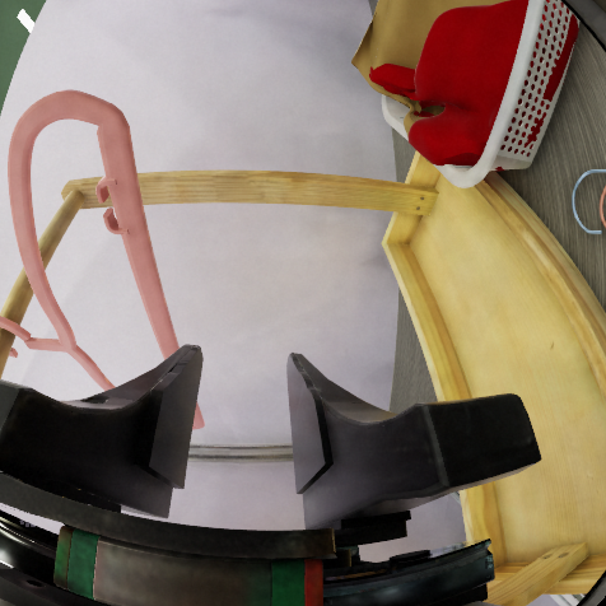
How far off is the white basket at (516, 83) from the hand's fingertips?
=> The fingertips are 27.7cm from the white basket at (516, 83).
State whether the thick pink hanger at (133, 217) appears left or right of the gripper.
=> That's left.
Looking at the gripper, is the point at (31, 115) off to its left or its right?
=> Left for the point at (31, 115).
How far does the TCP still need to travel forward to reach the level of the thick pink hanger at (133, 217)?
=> Close to 5.8cm.
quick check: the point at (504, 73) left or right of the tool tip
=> Right, judging by the image.
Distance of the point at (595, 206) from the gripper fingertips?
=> About 32.6cm straight-line.
